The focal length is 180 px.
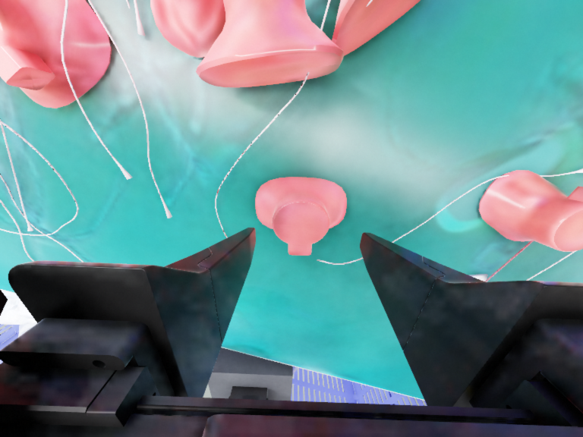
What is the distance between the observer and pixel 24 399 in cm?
3.3

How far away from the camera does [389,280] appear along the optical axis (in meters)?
0.08

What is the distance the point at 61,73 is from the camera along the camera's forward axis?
0.12m

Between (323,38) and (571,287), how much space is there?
0.388 feet

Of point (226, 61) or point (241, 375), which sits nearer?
point (226, 61)

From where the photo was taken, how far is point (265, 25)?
3.31 inches

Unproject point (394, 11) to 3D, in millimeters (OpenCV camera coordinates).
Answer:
(60, -120, 107)

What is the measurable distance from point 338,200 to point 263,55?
0.361 feet

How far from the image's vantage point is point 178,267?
0.06m

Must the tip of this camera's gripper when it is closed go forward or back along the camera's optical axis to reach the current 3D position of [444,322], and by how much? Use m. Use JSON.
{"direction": "back", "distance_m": 0.055}

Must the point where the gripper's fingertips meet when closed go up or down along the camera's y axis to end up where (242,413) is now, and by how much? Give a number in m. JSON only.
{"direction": "down", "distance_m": 0.027}

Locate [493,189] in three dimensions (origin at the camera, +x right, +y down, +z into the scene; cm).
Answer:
(17.4, -2.5, 15.9)

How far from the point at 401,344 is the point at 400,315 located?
1.1 cm

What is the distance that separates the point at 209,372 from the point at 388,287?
0.08 m

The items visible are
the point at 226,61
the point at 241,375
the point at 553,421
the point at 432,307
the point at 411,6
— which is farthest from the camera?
the point at 241,375

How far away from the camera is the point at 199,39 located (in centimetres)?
11.8

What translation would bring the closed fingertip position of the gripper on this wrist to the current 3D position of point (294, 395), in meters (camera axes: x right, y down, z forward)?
(0.006, 0.811, 0.747)

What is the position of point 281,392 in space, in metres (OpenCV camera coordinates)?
(-0.018, 0.297, 0.316)

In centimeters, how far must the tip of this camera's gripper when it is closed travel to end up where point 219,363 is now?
32.6

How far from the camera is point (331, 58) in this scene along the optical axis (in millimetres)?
97

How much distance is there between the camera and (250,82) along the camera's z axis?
0.404ft

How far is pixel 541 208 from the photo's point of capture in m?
0.14

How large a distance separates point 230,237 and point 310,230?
6.4cm

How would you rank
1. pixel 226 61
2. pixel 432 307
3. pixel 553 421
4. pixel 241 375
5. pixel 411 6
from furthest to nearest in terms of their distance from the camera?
pixel 241 375 > pixel 411 6 > pixel 226 61 > pixel 432 307 > pixel 553 421

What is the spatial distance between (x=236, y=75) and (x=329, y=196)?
102 mm
